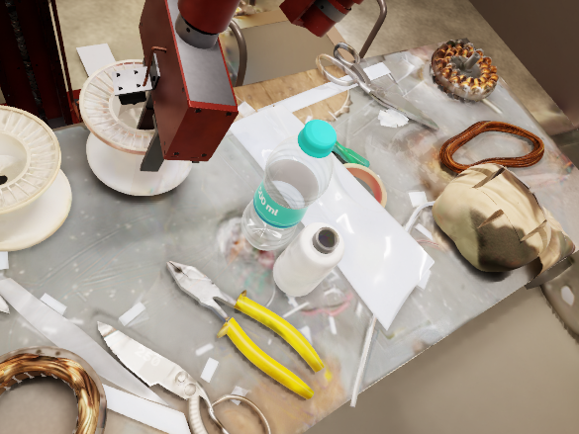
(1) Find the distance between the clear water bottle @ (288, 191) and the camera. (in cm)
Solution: 45.9 cm
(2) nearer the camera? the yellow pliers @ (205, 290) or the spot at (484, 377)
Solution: the yellow pliers @ (205, 290)
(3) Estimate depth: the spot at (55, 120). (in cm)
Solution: 121.6 cm
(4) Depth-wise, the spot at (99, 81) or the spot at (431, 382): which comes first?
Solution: the spot at (99, 81)
